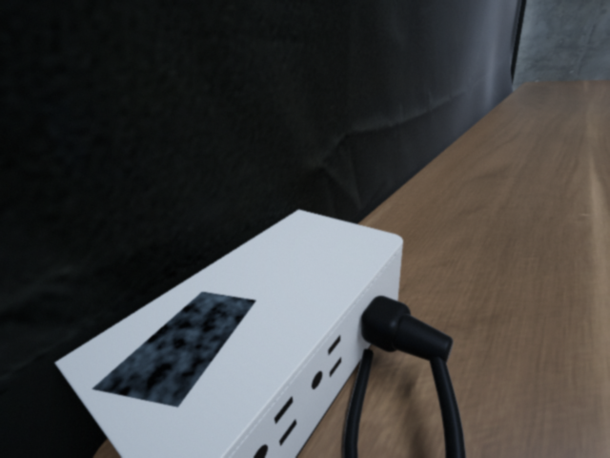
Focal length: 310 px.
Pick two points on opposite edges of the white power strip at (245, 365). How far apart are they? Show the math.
Physical size ≈ 12.8 cm
Opposite edges: (114, 448), (400, 269)
Size in pixels = √((400 − 114)² + (448 − 269)²) = 337 px
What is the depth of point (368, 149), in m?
0.26
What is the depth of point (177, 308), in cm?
12.6
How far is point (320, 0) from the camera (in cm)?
16.4
